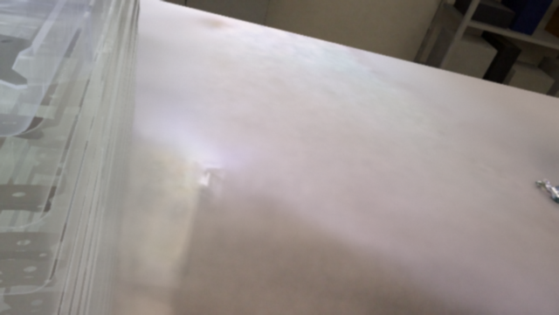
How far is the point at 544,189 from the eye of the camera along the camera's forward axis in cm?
55.0

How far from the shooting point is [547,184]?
1.841 feet

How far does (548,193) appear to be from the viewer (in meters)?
0.541

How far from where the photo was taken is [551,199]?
53.8cm
